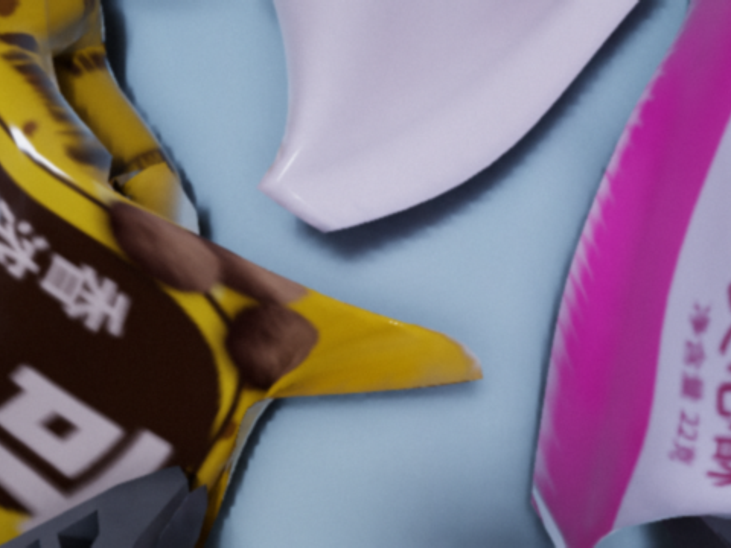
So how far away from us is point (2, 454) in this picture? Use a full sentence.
The distance between the lens and point (2, 454) is 0.119 metres.

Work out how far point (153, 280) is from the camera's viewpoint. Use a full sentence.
The z-distance from the camera to point (153, 280) is 0.122 metres.

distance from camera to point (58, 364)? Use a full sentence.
In this image, the depth of point (58, 364) is roughly 0.119 metres.

